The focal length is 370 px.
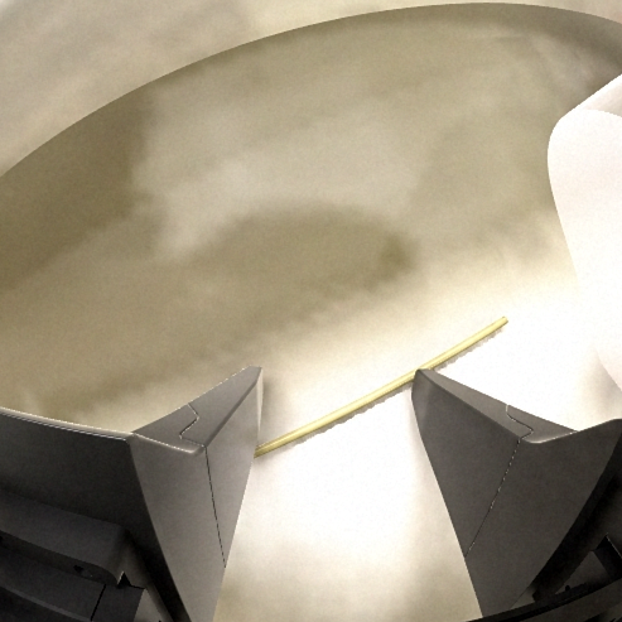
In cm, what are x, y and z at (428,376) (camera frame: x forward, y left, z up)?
(9.8, -3.3, -1.8)

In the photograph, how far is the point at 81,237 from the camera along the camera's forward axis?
0.117 meters

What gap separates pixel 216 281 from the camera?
117 mm

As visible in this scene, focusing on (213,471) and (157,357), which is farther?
(157,357)

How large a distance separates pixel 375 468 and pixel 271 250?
0.078 m

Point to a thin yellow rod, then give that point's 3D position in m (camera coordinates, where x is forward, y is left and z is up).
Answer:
(447, 353), at (0.113, -0.044, -0.014)

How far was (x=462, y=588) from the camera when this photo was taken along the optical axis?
0.102 m

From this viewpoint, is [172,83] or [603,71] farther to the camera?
[603,71]

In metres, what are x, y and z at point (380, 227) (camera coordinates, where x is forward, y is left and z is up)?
(0.123, -0.024, 0.028)

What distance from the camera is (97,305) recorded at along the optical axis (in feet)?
0.372

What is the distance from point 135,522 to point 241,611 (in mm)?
100

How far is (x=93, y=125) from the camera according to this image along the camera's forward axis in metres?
0.125

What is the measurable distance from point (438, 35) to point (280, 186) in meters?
0.124

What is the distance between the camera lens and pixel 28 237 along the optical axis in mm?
116

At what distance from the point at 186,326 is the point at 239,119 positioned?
81mm

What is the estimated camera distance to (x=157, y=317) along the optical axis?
11.4 centimetres

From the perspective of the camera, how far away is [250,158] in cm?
12.5
